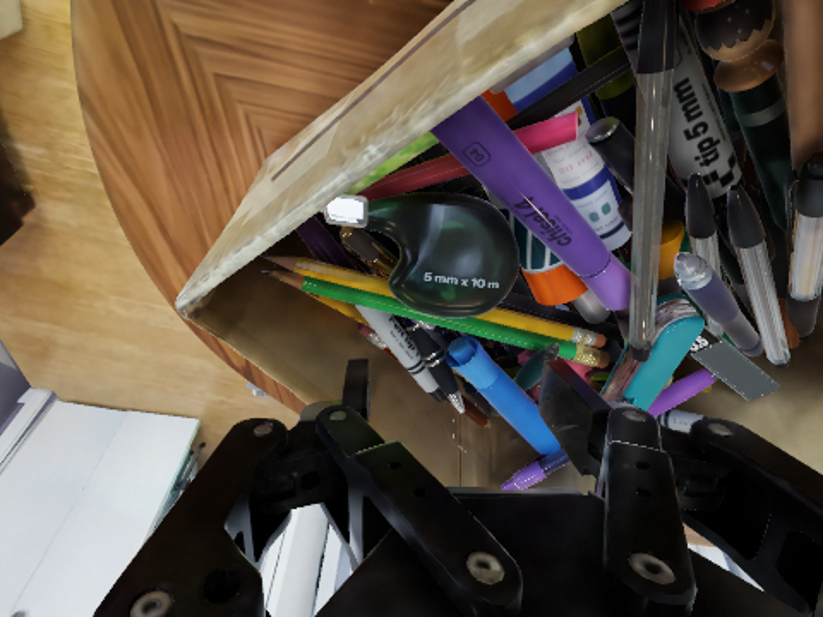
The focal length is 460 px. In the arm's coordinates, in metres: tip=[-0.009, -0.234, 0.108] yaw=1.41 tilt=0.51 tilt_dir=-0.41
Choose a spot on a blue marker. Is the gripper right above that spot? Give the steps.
Blue marker: at (508, 391)
Where the gripper would land: (451, 317)
Offset right in the picture ≈ 0.035 m
Offset up in the picture ≈ -0.055 m
Picture right, in the arm's axes = (cos(yaw), sin(yaw)) = (cos(1.41), sin(1.41)) = (0.160, 0.987)
Picture up, in the arm's axes = (-sin(yaw), cos(yaw)) = (-0.987, 0.160)
Move = offset right × picture right + offset up × picture up = 0.035 × (0.160, 0.987) + (-0.055) × (-0.987, 0.160) = (0.060, 0.026) m
Goal = tip + move = (-0.009, -0.234) + (0.060, 0.026) = (0.051, -0.208) m
Length of the move = √(0.060² + 0.026²) = 0.065 m
Lined up (within 0.02 m)? 0.065 ≥ 0.02, so no
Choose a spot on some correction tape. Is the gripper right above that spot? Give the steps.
Correction tape: at (468, 269)
Where the gripper would land: (451, 317)
Offset right in the picture ≈ 0.004 m
Offset up in the picture ≈ 0.020 m
Picture right, in the arm's axes = (cos(yaw), sin(yaw)) = (cos(1.41), sin(1.41)) = (0.160, 0.987)
Picture up, in the arm's axes = (-sin(yaw), cos(yaw)) = (-0.987, 0.160)
Move = offset right × picture right + offset up × picture up = 0.004 × (0.160, 0.987) + 0.020 × (-0.987, 0.160) = (-0.019, 0.007) m
Goal = tip + move = (-0.009, -0.234) + (-0.019, 0.007) = (-0.028, -0.227) m
Length of the move = √((-0.019)² + 0.007²) = 0.02025 m
Lined up (within 0.02 m)? 0.02025 ≥ 0.02, so no
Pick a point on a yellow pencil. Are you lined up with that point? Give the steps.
Yellow pencil: at (357, 281)
Where the gripper would land: (451, 317)
Offset right in the picture ≈ -0.042 m
Offset up in the picture ≈ 0.007 m
Picture right, in the arm's axes = (cos(yaw), sin(yaw)) = (cos(1.41), sin(1.41)) = (0.160, 0.987)
Picture up, in the arm's axes = (-sin(yaw), cos(yaw)) = (-0.987, 0.160)
Move = offset right × picture right + offset up × picture up = -0.042 × (0.160, 0.987) + 0.007 × (-0.987, 0.160) = (-0.014, -0.040) m
Goal = tip + move = (-0.009, -0.234) + (-0.014, -0.040) = (-0.023, -0.274) m
Length of the move = √((-0.014)² + (-0.040)²) = 0.042 m
Lined up (within 0.02 m)? 0.042 ≥ 0.02, so no
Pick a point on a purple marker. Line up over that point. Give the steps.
Purple marker: at (580, 240)
Where the gripper would land: (451, 317)
Offset right in the picture ≈ 0.041 m
Offset up in the picture ≈ 0.039 m
Picture right, in the arm's axes = (cos(yaw), sin(yaw)) = (cos(1.41), sin(1.41)) = (0.160, 0.987)
Picture up, in the arm's axes = (-sin(yaw), cos(yaw)) = (-0.987, 0.160)
Move = offset right × picture right + offset up × picture up = 0.041 × (0.160, 0.987) + 0.039 × (-0.987, 0.160) = (-0.032, 0.047) m
Goal = tip + move = (-0.009, -0.234) + (-0.032, 0.047) = (-0.041, -0.187) m
Length of the move = √((-0.032)² + 0.047²) = 0.057 m
Lined up before the move (within 0.02 m)? 0.057 ≥ 0.02, so no
